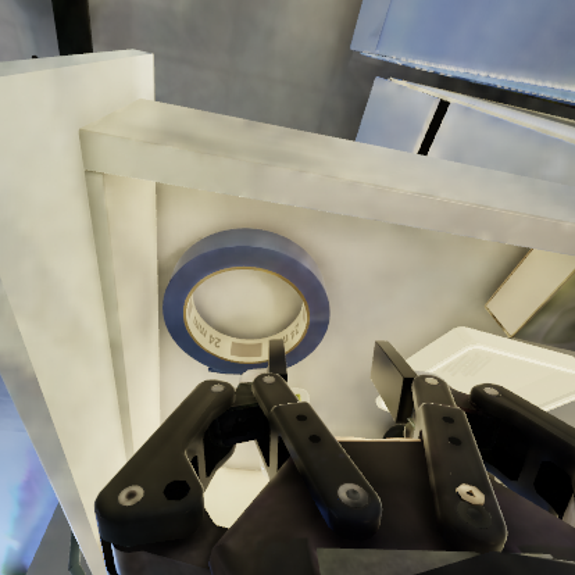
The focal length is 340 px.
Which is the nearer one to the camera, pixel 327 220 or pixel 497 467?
pixel 497 467

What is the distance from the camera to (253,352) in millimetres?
248

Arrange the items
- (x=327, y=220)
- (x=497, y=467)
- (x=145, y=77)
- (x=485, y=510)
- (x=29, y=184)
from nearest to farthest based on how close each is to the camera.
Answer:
1. (x=485, y=510)
2. (x=29, y=184)
3. (x=497, y=467)
4. (x=145, y=77)
5. (x=327, y=220)

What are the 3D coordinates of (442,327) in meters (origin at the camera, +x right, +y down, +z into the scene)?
(0.116, 0.033, 0.268)

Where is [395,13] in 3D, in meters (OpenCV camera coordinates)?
(0.142, -0.367, 0.513)

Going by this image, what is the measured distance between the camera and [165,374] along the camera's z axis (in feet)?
0.925

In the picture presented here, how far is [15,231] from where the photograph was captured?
0.085 meters

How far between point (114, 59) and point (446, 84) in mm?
906

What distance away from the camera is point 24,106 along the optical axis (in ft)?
0.276

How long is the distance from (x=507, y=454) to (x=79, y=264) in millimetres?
168

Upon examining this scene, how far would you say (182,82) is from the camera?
808 millimetres

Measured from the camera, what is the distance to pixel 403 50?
1.531 ft

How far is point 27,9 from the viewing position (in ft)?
2.360

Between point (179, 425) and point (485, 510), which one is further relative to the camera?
point (179, 425)

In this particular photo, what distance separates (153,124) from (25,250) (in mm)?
72

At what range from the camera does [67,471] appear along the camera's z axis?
0.438ft

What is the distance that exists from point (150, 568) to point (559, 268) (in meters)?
0.239
